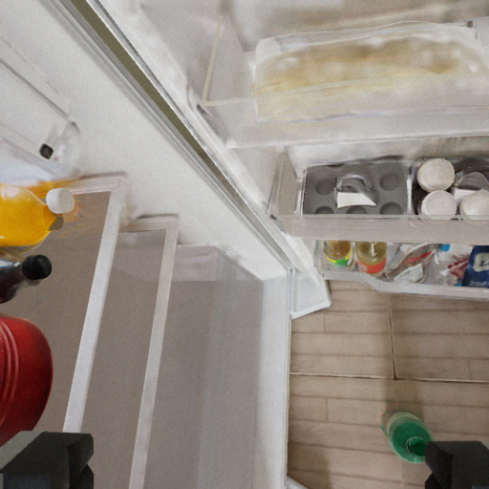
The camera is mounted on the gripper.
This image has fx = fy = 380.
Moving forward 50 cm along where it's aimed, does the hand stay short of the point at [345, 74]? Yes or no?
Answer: No.
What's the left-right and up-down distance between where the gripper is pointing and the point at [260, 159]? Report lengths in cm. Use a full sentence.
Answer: The end effector points straight at the point at [260, 159] after shifting 0.3 cm to the right and 14.8 cm up.
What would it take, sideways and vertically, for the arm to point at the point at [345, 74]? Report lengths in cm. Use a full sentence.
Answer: The sideways and vertical offset from the gripper's axis to the point at [345, 74] is 7.1 cm to the right and 18.2 cm up.
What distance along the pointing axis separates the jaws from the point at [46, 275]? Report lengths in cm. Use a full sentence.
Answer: The fingertips would draw level with the point at [46, 275] after a forward move of 36.4 cm.
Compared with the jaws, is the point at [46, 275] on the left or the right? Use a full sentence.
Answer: Measured against the claw, the point at [46, 275] lies left.
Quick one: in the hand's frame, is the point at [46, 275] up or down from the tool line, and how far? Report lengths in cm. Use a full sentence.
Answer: On the wrist cam picture, the point at [46, 275] is away from where the fingers aim, vertically, by 0.2 cm up.
